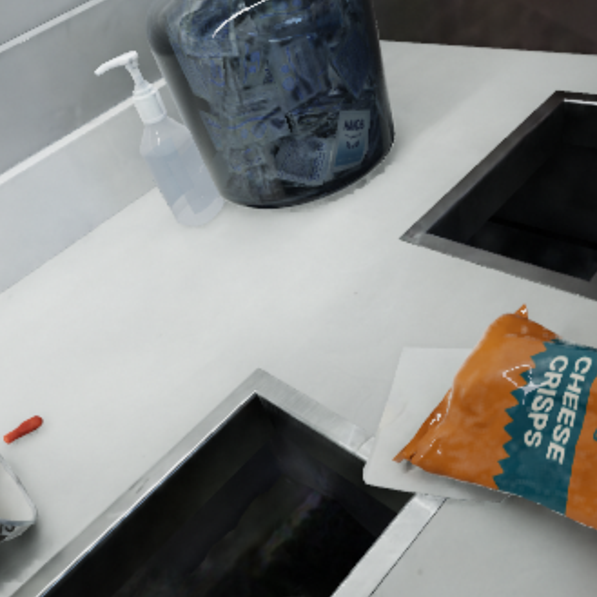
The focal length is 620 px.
Is it the case that the clear pump bottle @ [198, 205] lies farther from the camera than point [596, 512]? Yes or no?
yes
What's the straight distance from point [579, 352] over to the clear pump bottle @ [198, 205]?
The 3D distance between point [579, 352] and the clear pump bottle @ [198, 205] comes to 456 millimetres.
how far away is point [57, 86] from the camera in this shot
In this image, the depth of point [57, 86] is roughly 684 millimetres.
How far away does point [106, 418] sit from the point where this was shot?
Relative to the camera, point [106, 418] sits at a depth of 495 millimetres.
Need depth of point [48, 191] from the camera.
Along the camera's viewing axis, point [48, 191] is 691 millimetres out.
Camera-to-point [579, 352] range?
The z-distance from the camera to point [579, 352] is 300 millimetres.
depth from camera for point [39, 412]
In this image, the depth of point [39, 412] is roughly 523 millimetres.
distance from camera to point [307, 447]?
Measured from the camera, point [307, 447] is 466 millimetres away.
